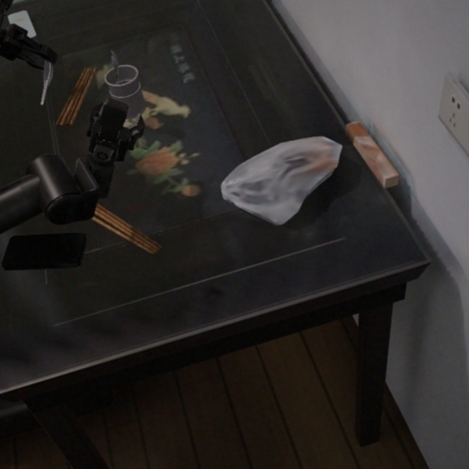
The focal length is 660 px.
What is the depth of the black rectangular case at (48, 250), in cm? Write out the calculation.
Real span ~ 17.5 cm
Opposite edges: (5, 252), (85, 249)
Span in pixels = sqrt((85 - 5)**2 + (252 - 249)**2) = 80 px
Distance = focal length * real span / span in pixels = 660 * 17.5 / 80 = 144.4 cm
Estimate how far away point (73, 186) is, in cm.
120.5
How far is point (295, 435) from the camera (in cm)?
193.5
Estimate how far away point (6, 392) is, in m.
1.20
